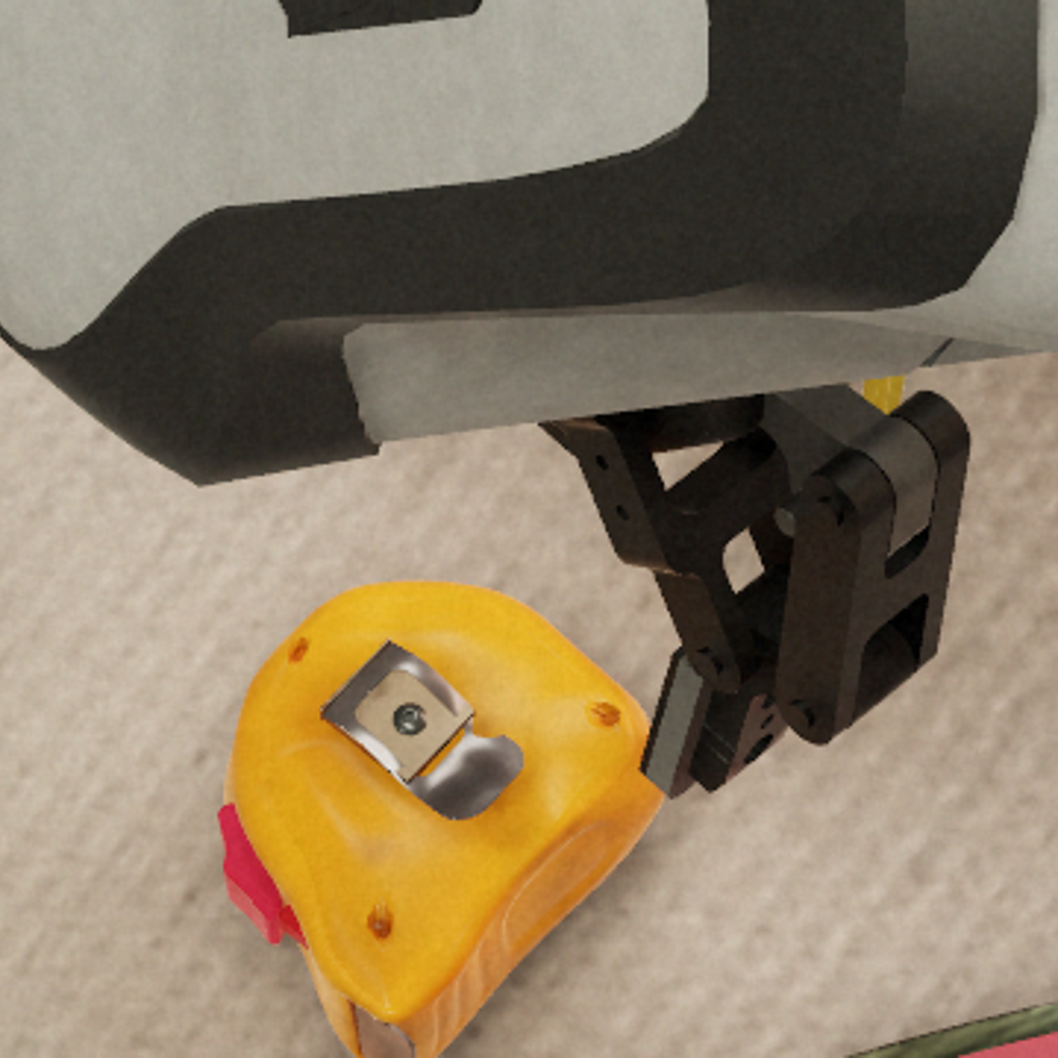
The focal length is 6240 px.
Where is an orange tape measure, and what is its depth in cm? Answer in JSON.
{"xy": [412, 821], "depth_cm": 105.0}
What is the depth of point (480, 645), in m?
1.063
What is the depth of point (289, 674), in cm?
106.4
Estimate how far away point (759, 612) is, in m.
0.956
